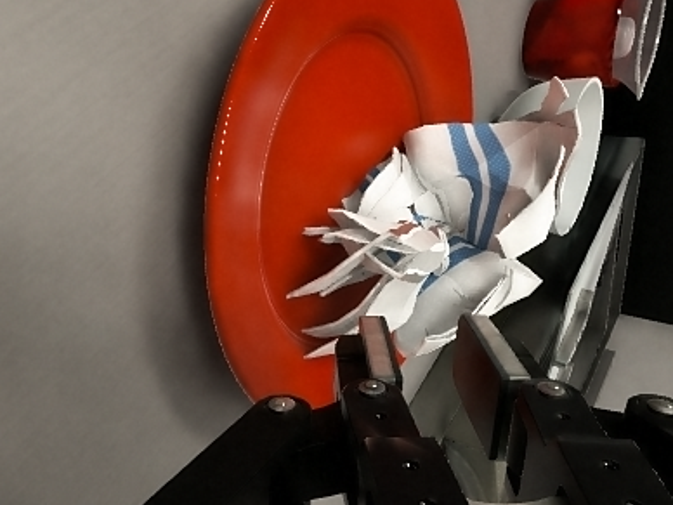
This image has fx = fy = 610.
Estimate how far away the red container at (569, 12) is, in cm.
52.6
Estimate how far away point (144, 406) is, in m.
0.28
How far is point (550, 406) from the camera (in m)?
0.12
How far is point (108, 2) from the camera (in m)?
0.21
